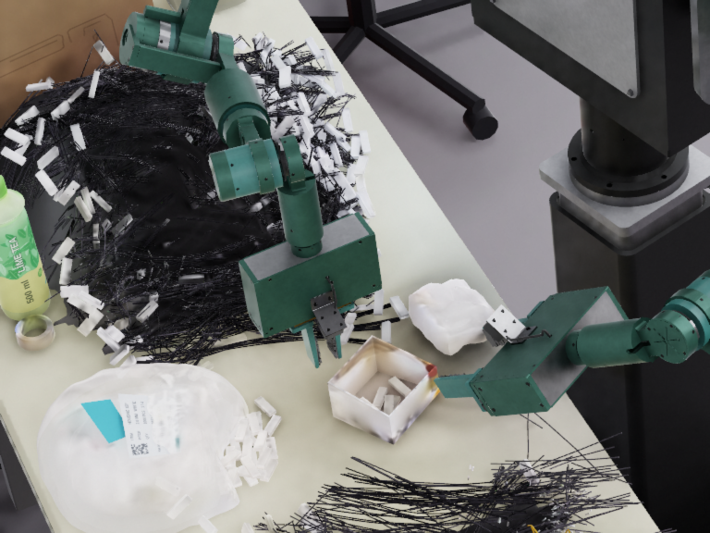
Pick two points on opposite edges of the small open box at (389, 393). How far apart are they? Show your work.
Physical size ≈ 11.0 cm
Edge pixels: (339, 369), (423, 409)
Apparent size = sqrt((423 - 339)^2 + (409 - 369)^2) = 93 px
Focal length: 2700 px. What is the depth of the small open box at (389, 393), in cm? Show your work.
Depth = focal length * physical size / apparent size = 2700 * 11.0 / 93 = 319.4 cm
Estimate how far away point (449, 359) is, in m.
3.221
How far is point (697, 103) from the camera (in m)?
2.764
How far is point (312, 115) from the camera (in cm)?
347.0
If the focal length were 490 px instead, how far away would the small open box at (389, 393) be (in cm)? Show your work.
Depth = focal length * physical size / apparent size = 490 * 11.0 / 93 = 58.0 cm
